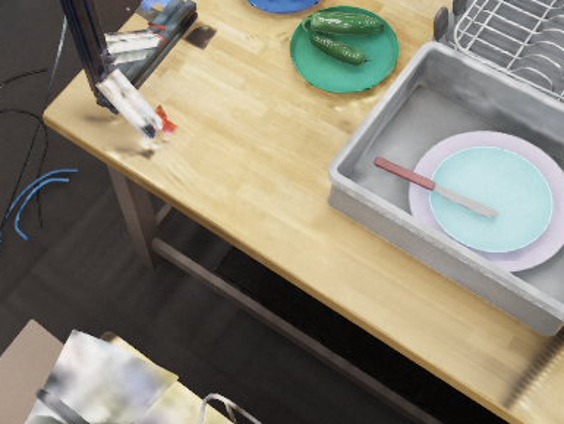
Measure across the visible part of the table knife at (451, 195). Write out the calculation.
Actual size ≈ 19.5 cm
Edges: (375, 160), (495, 215)
Size in pixels = √((495 − 375)² + (215 − 160)²) = 132 px
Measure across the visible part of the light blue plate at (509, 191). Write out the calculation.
Actual size ≈ 17.9 cm
Edges: (429, 199), (551, 199)
Size in pixels = 551 − 429 = 122 px
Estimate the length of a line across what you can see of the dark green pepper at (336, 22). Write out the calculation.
Actual size ≈ 13.7 cm
Edges: (303, 20), (383, 26)
Size in pixels = √((383 − 303)² + (26 − 20)²) = 80 px
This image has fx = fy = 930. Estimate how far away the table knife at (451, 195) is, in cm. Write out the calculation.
Depth = focal length × actual size ÷ size in pixels = 930 × 19.5 ÷ 132 = 137.4 cm
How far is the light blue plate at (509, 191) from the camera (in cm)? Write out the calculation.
Depth = focal length × actual size ÷ size in pixels = 930 × 17.9 ÷ 122 = 136.5 cm
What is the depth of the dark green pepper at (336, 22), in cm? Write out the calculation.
Depth = focal length × actual size ÷ size in pixels = 930 × 13.7 ÷ 80 = 159.3 cm
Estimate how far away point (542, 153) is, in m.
1.429
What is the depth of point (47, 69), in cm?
256.0
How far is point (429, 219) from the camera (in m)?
1.416
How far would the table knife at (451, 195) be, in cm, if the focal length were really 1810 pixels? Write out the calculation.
Depth = focal length × actual size ÷ size in pixels = 1810 × 19.5 ÷ 132 = 267.4 cm
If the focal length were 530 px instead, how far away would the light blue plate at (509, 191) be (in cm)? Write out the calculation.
Depth = focal length × actual size ÷ size in pixels = 530 × 17.9 ÷ 122 = 77.8 cm
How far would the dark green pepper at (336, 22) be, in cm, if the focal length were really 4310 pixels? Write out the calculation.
Depth = focal length × actual size ÷ size in pixels = 4310 × 13.7 ÷ 80 = 738.1 cm
